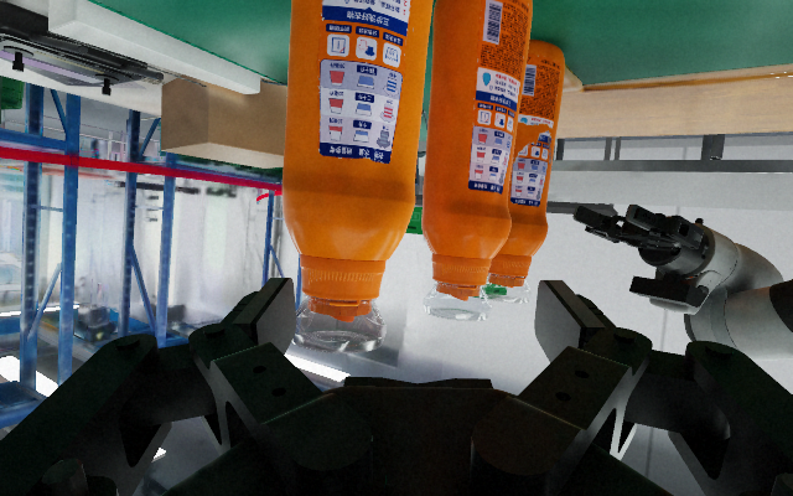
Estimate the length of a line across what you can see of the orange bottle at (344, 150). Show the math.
Real span ≈ 8.1 cm
Opposite edges: (285, 147), (417, 154)
Apparent span = √((417 − 285)² + (154 − 147)²) = 132 px
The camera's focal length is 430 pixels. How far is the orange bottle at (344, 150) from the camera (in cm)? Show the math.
Depth = focal length × real span ÷ apparent span = 430 × 8.1 ÷ 132 = 26.4 cm
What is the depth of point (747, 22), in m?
0.413
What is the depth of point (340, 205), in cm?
24.2
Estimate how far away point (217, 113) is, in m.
0.699
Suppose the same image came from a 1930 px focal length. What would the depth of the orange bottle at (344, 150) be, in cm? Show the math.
Depth = focal length × real span ÷ apparent span = 1930 × 8.1 ÷ 132 = 118.4 cm
